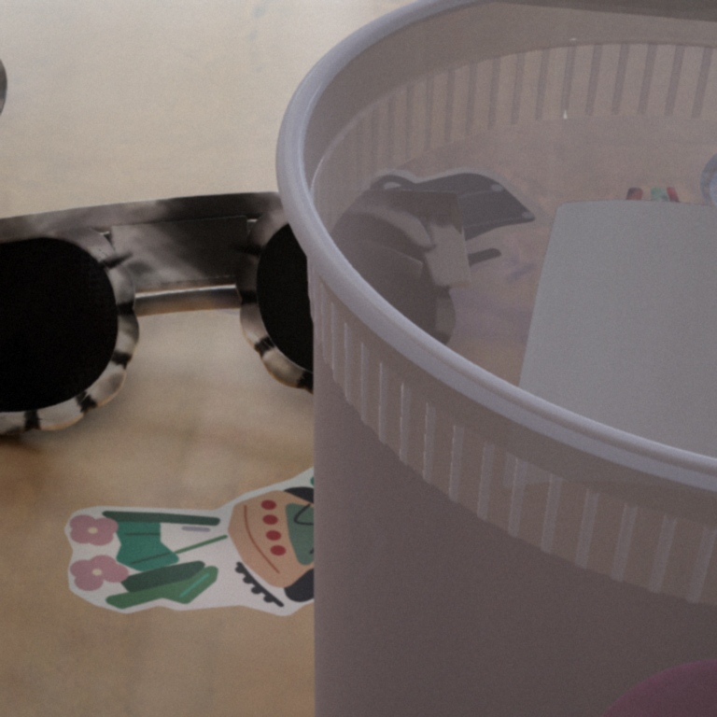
- The spot at (x=125, y=187) and the spot at (x=110, y=498): which is further from the camera?
- the spot at (x=125, y=187)
- Estimate depth: the spot at (x=31, y=639).
- 36.0 cm
- How far is it from the spot at (x=127, y=471) over to the spot at (x=31, y=639)?
- 5.1 cm
- Is the camera more than 80 cm away from the spot at (x=202, y=32)? Yes or no?
- no
- Please tell me the depth of the spot at (x=14, y=240) as seen from the camera.
- 41.8 cm
- What distance is the spot at (x=285, y=561) from the camera at?
- 38.3 cm
